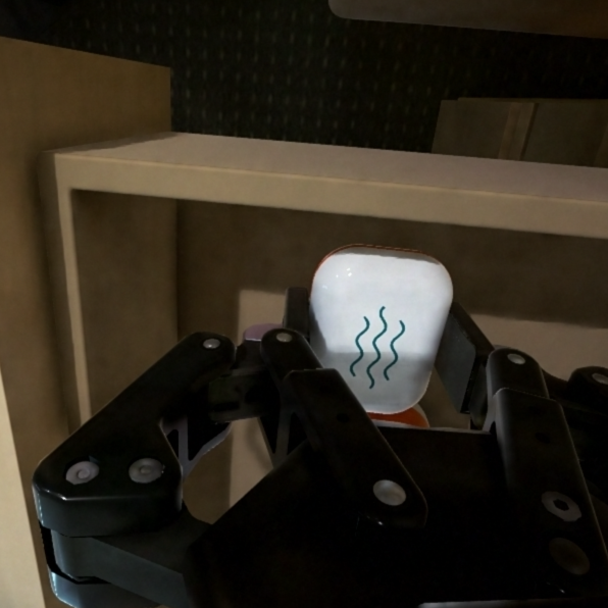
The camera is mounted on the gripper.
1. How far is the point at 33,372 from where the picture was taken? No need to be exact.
About 12 cm
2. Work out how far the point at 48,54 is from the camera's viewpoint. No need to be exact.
About 11 cm
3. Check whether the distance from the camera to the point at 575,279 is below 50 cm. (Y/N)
Y
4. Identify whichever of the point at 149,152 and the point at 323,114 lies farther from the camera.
The point at 323,114
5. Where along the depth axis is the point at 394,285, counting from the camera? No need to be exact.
About 14 cm
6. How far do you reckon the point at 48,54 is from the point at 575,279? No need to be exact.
About 21 cm
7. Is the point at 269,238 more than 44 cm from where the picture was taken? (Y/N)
N
